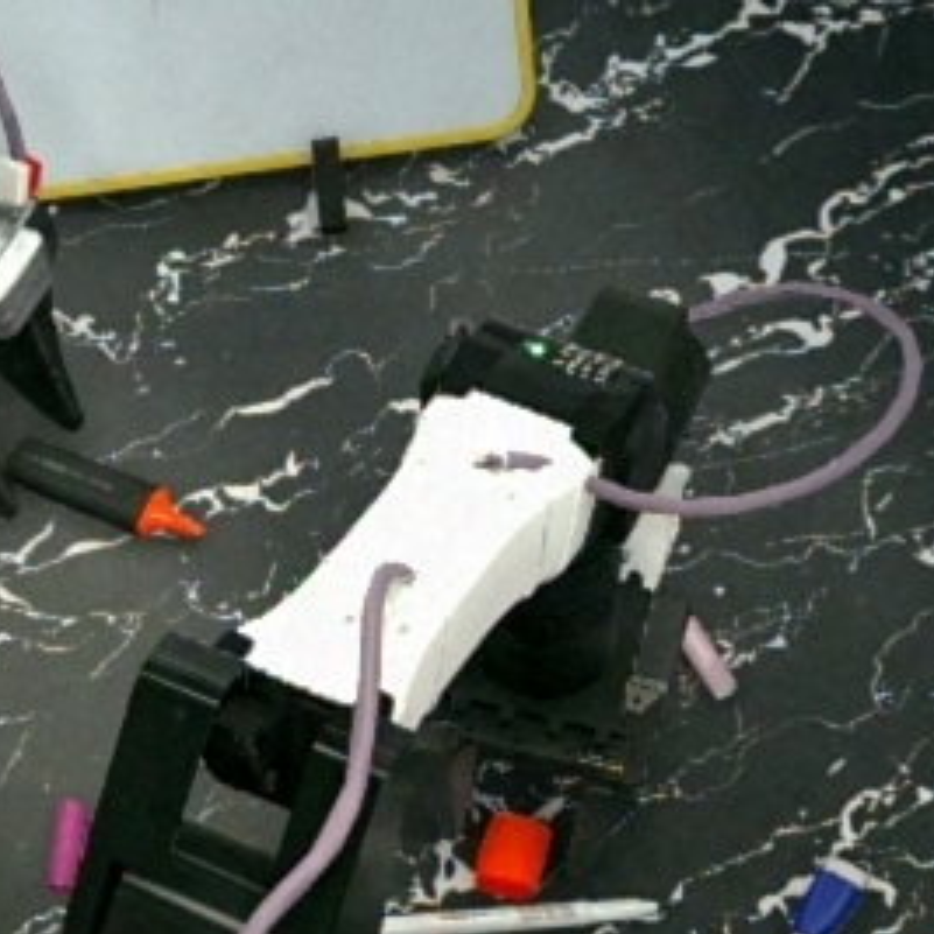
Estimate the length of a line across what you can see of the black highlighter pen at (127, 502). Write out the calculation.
Real size ≈ 10.1 cm
Opposite edges: (8, 454), (202, 532)
Size in pixels = √((202 - 8)² + (532 - 454)²) = 209 px
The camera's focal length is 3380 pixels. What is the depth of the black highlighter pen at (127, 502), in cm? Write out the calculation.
Depth = focal length × real size / size in pixels = 3380 × 10.1 / 209 = 163.3 cm
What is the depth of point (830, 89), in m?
1.65
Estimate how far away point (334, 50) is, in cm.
160.2
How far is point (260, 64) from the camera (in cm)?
160.4
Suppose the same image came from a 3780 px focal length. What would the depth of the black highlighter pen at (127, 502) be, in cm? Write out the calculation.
Depth = focal length × real size / size in pixels = 3780 × 10.1 / 209 = 182.7 cm
